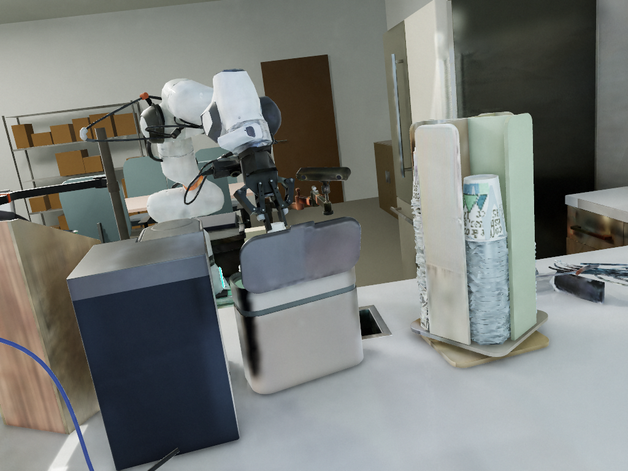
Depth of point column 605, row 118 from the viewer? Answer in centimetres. 224
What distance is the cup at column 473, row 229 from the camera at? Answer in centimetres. 92
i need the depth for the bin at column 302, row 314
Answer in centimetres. 95
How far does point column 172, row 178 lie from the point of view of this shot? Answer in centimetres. 159
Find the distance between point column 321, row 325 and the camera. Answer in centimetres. 97
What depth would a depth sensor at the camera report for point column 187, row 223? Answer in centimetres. 100
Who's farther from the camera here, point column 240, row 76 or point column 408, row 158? point column 408, row 158
